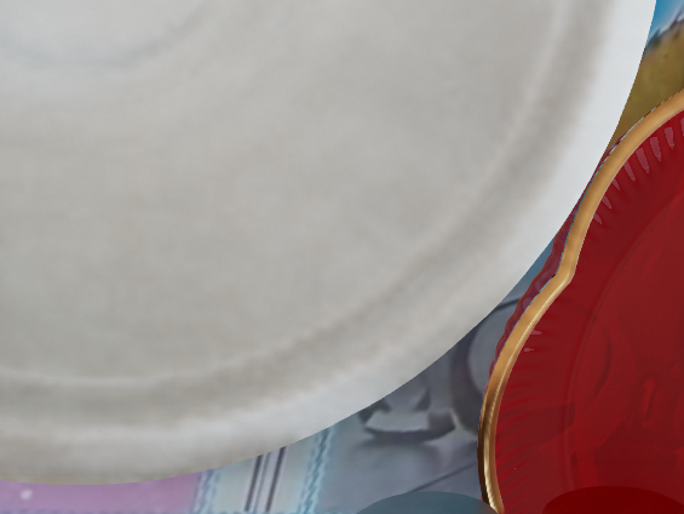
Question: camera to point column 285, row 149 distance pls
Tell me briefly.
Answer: Maybe 20.6 centimetres.

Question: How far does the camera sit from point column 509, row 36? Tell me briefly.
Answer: I'd estimate 19.2 centimetres.

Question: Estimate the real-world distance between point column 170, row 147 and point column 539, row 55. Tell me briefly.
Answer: My estimate is 5.6 centimetres.

